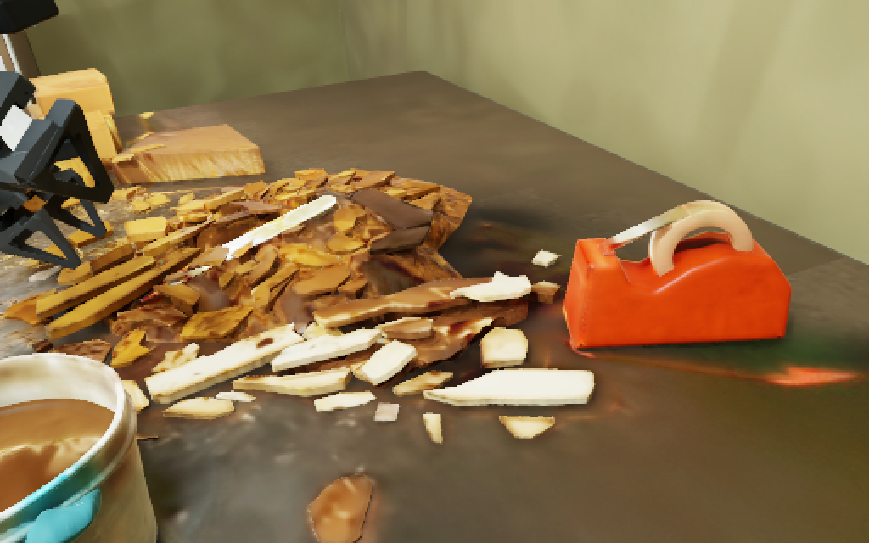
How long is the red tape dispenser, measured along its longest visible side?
Approximately 175 mm
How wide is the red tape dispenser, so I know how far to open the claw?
Approximately 120 mm
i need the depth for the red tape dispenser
Approximately 571 mm
